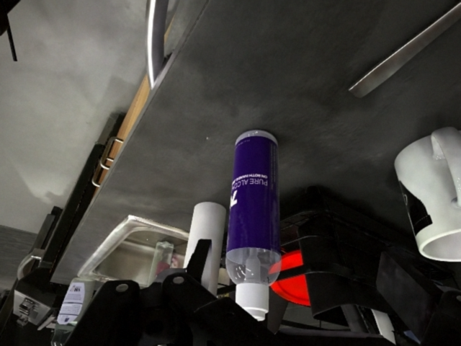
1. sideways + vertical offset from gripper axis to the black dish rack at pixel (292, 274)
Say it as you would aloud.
Right: three centimetres, then down: nine centimetres
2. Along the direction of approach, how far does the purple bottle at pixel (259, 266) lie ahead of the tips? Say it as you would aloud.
Six centimetres
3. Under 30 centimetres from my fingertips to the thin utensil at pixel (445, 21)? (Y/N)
Y
